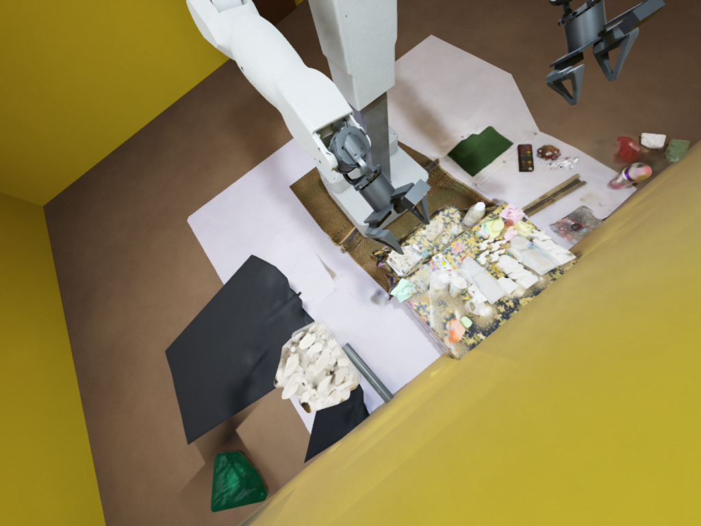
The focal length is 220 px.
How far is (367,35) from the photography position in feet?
1.969

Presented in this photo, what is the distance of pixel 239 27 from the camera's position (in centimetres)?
39.9

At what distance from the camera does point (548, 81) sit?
50.7cm

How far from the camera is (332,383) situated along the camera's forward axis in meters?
1.063

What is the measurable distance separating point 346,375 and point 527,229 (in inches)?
42.58

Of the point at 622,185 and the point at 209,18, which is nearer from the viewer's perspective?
the point at 209,18

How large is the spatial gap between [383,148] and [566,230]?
3.803 feet

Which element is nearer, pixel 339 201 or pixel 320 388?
pixel 320 388

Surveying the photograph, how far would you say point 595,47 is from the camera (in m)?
0.455

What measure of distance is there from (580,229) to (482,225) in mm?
649

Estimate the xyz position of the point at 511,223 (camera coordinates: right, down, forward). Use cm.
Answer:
(76.2, -18.7, 104.4)

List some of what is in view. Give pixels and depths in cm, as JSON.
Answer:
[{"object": "grey pipe", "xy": [372, 379], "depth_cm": 121.1}, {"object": "plastic bag", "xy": [572, 232], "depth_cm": 123.5}]

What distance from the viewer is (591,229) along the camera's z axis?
1216mm

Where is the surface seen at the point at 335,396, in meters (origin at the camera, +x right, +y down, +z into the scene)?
(-0.069, 0.625, 1.027)

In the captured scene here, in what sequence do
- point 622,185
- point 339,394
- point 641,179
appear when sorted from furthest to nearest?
point 622,185
point 641,179
point 339,394

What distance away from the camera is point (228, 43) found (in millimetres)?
435

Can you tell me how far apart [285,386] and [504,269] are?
1.152 metres

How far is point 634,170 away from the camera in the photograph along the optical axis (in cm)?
115.5
